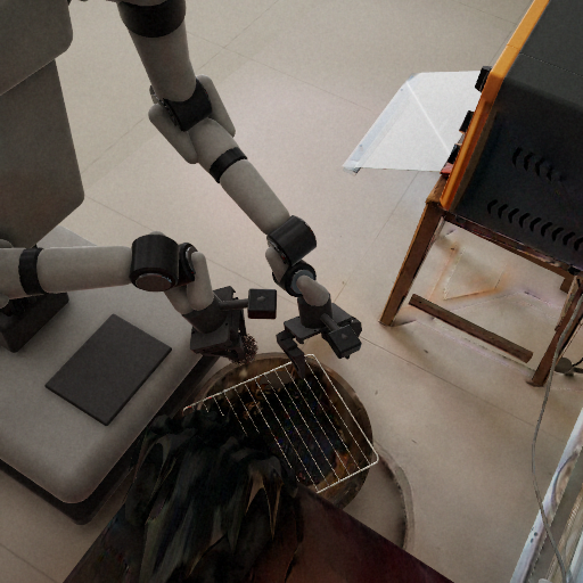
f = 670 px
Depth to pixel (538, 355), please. 5.4 ft
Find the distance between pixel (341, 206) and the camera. 6.2 ft
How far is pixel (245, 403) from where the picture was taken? 4.7 ft
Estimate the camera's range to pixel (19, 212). 3.0 ft
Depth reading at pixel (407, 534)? 4.5 ft
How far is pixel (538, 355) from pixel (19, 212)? 4.1 ft
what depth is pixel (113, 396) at 4.1 ft
